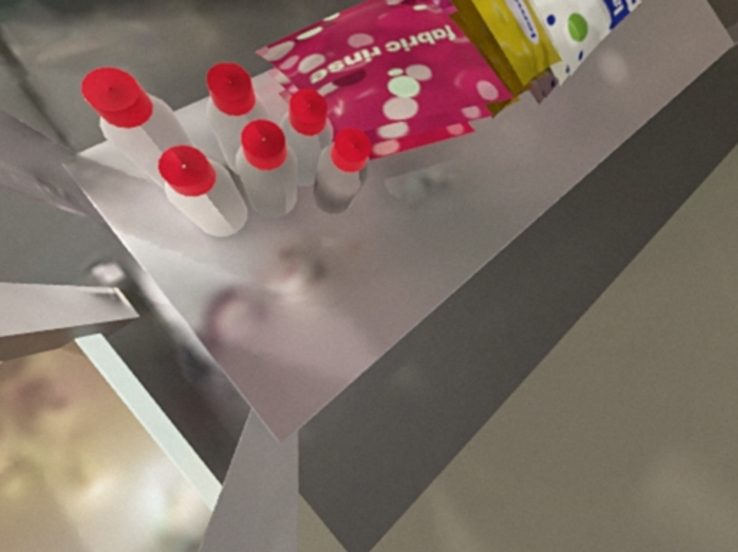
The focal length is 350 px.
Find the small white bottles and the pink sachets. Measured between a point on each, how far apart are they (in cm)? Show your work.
Small white bottles: pixel (310, 129), depth ≈ 29.3 cm
Pink sachets: pixel (425, 48), depth ≈ 38.4 cm
Gap in the image plane ≈ 15.3 cm
Depth gap = 38.4 - 29.3 = 9.1 cm
Total distance = √(gap in the image plane² + depth gap²) = √(15.3² + 9.1²) = 17.8 cm
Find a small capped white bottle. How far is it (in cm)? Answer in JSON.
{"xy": [264, 158], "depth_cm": 25.0}
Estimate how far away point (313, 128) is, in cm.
29.2
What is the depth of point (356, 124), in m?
0.352
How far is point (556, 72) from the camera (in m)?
0.490
